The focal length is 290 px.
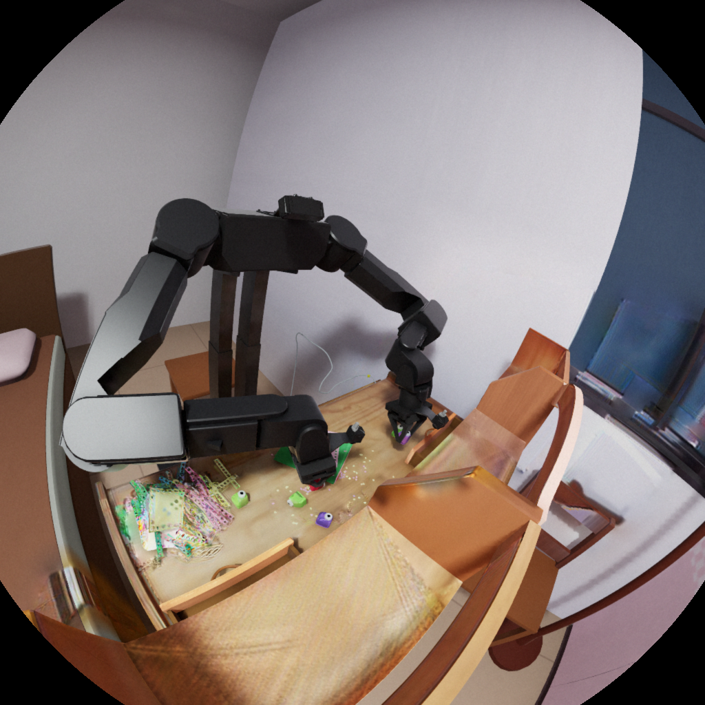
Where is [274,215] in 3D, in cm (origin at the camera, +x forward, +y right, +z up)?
(51.8, -15.6, 27.2)

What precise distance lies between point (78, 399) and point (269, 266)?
43.8 centimetres

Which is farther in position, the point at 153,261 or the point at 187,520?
the point at 187,520

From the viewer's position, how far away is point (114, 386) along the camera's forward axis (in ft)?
1.072

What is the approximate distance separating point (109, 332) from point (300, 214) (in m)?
0.372

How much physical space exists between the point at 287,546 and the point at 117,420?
34.0 cm

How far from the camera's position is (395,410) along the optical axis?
2.047 feet

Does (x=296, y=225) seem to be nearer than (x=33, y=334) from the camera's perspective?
Yes

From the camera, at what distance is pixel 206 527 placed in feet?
1.396

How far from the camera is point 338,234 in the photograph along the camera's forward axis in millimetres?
663

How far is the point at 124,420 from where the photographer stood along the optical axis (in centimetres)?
26.1

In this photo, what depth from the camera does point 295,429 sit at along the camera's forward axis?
410 millimetres

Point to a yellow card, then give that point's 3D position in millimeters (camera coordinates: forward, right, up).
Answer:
(161, 515), at (383, -344, -293)

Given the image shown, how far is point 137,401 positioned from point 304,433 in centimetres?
23.8

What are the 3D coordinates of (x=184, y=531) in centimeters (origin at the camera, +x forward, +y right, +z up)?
(39.9, -31.1, -33.1)

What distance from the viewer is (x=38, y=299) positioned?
0.880 m

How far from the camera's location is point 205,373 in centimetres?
127.7
